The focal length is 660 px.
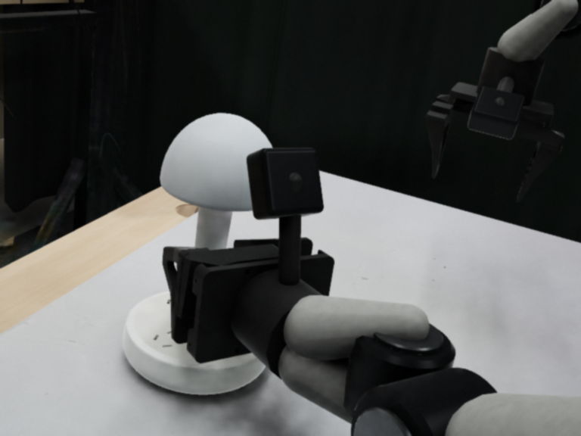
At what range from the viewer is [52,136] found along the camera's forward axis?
2.065 metres

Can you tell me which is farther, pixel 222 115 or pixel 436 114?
pixel 436 114

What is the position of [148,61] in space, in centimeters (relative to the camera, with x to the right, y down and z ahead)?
(-43.7, -48.1, 203.2)

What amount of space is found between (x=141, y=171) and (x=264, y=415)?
177.1 cm

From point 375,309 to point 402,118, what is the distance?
158.3 centimetres

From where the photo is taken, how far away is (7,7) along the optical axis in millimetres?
1735

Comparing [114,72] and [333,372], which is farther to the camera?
[114,72]

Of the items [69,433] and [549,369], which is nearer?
[69,433]

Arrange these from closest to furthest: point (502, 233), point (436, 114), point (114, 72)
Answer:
point (436, 114), point (502, 233), point (114, 72)

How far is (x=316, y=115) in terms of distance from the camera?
1.908 m

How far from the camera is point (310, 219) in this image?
0.868 meters

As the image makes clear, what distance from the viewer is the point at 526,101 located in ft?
2.159

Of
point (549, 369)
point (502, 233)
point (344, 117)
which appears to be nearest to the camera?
point (549, 369)

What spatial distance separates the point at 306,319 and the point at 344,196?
60.5 centimetres

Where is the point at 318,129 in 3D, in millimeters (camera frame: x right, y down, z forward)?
(83, -257, 1926)

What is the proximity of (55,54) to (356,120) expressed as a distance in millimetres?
918

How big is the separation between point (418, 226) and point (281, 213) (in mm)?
545

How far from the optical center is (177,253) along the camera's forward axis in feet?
1.444

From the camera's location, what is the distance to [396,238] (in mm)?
856

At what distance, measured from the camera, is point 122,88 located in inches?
70.25

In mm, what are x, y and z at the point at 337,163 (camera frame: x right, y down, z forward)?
(139, -164, 1970)

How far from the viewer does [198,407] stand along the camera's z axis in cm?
48.7
